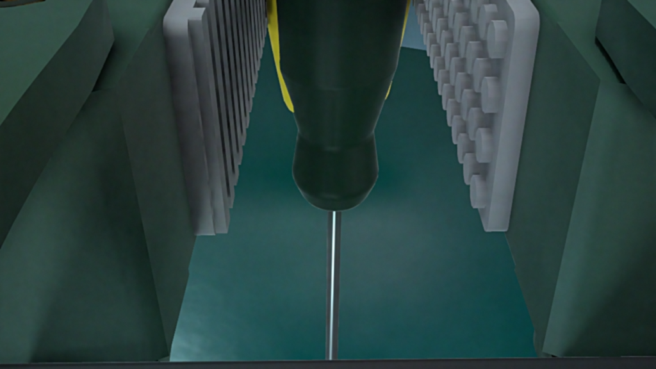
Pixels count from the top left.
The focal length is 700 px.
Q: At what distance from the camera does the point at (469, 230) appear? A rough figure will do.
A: 9 in.
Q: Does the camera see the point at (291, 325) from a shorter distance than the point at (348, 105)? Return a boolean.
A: False
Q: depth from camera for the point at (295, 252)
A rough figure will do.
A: 9 in.
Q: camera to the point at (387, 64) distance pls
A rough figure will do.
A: 5 in.
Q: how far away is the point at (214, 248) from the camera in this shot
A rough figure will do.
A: 9 in.
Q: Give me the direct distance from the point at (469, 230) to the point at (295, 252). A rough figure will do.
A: 2 in.
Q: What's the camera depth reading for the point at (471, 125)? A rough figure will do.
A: 3 in.
